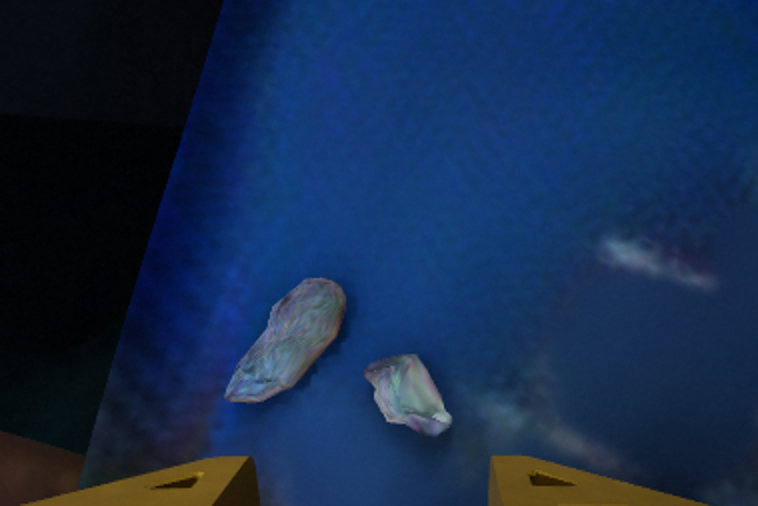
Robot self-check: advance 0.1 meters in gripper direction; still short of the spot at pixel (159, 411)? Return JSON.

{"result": false}

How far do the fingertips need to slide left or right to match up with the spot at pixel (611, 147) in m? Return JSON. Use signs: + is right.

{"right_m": 0.048}

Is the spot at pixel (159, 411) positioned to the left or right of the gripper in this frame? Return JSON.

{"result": "left"}

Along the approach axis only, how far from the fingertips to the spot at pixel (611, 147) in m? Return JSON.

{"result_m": 0.095}

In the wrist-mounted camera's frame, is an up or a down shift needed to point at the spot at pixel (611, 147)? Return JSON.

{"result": "up"}

